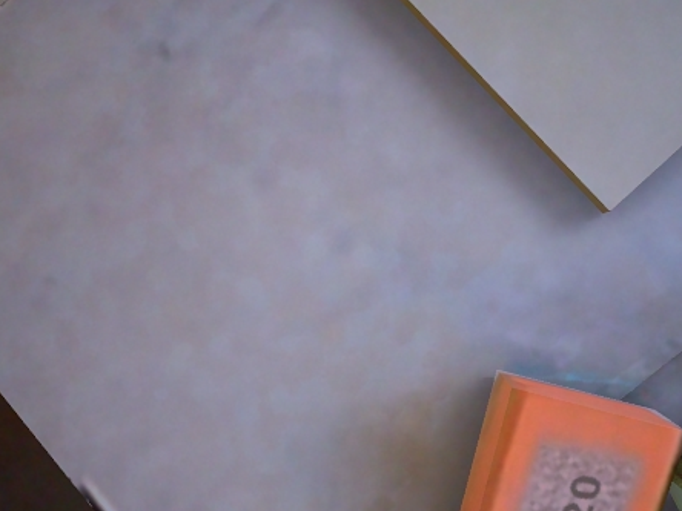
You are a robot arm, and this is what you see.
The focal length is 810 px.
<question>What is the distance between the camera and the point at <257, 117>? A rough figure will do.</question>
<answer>0.34 meters.</answer>
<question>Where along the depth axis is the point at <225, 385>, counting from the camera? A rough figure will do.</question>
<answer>0.34 meters.</answer>
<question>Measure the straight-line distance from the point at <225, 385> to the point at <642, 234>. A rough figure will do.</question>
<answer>0.18 meters.</answer>
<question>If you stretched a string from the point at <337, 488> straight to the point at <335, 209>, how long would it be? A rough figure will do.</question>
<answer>0.12 meters.</answer>
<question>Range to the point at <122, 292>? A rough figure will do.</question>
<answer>0.34 meters.</answer>
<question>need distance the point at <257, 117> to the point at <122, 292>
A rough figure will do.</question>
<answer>0.09 meters.</answer>
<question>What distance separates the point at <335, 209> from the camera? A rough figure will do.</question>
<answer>0.34 meters.</answer>
